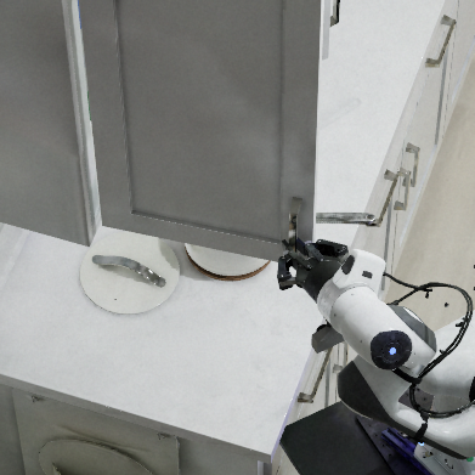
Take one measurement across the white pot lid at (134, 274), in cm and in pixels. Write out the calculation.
Physical size ≈ 20.2 cm
Edge pixels: (81, 263), (177, 284)
Apparent size = √((177 − 81)² + (284 − 263)²) = 98 px
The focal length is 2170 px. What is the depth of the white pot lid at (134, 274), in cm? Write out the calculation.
Depth = focal length × physical size / apparent size = 2170 × 20.2 / 98 = 447.3 cm
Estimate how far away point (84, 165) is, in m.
3.677
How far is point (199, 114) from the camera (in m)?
3.491
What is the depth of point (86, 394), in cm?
425.4
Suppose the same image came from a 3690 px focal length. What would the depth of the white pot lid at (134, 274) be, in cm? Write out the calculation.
Depth = focal length × physical size / apparent size = 3690 × 20.2 / 98 = 760.6 cm
